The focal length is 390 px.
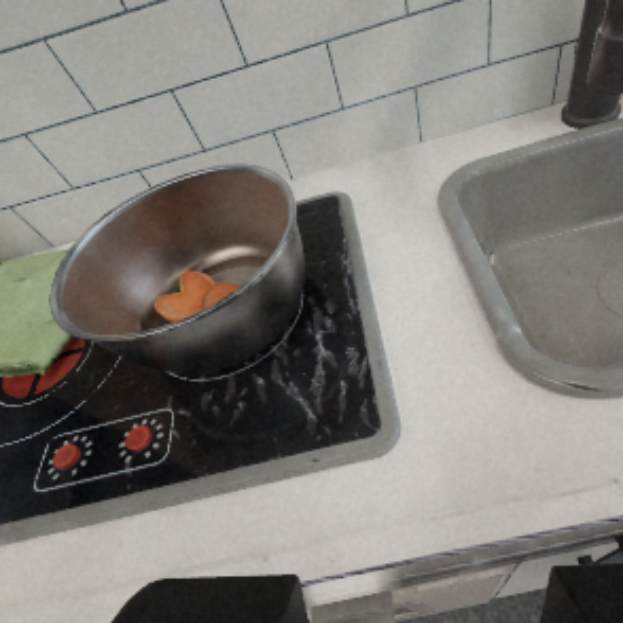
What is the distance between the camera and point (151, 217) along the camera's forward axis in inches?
10.06

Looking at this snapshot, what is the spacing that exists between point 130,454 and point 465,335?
0.166 meters

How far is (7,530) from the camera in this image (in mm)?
189

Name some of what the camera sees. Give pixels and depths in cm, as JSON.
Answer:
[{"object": "metal container", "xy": [244, 229], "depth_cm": 26.2}]

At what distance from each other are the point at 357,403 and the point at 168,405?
97 millimetres

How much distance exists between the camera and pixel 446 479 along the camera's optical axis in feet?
0.445

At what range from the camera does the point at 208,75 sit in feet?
0.918

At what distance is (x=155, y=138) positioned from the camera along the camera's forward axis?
0.307 meters

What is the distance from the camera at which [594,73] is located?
0.143 metres

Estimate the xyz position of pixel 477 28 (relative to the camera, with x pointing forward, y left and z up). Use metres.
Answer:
(0.254, -0.111, 0.169)

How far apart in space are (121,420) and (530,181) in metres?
0.283

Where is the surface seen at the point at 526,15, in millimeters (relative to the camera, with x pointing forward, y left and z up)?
(248, -139, 177)

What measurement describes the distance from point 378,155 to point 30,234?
0.271 metres

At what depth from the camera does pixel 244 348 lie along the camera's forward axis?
19.1 centimetres

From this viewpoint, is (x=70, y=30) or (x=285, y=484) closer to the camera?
(x=285, y=484)

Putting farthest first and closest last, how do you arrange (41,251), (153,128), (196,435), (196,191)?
(41,251) → (153,128) → (196,191) → (196,435)

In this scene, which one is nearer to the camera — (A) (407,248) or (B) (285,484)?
(B) (285,484)

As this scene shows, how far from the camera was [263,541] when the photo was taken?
14.7 cm
